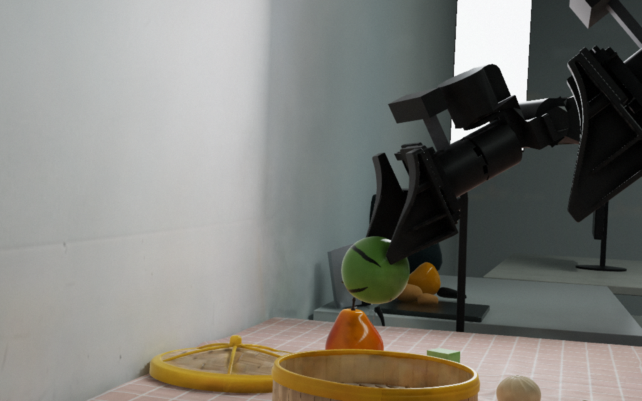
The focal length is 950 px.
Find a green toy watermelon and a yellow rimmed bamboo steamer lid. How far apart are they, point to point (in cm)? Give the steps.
Green toy watermelon: at (386, 280), depth ~ 101.6 cm
Yellow rimmed bamboo steamer lid: at (221, 374), depth ~ 115.4 cm
Offset in the image plane ~ 22.9 cm
Depth offset = 115.4 - 101.6 = 13.8 cm
Straight-line distance = sqrt(offset in the image plane**2 + depth offset**2) = sqrt(22.9**2 + 13.8**2) = 26.7 cm
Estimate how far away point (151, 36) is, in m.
1.213
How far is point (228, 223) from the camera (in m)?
1.553
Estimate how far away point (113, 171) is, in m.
1.126
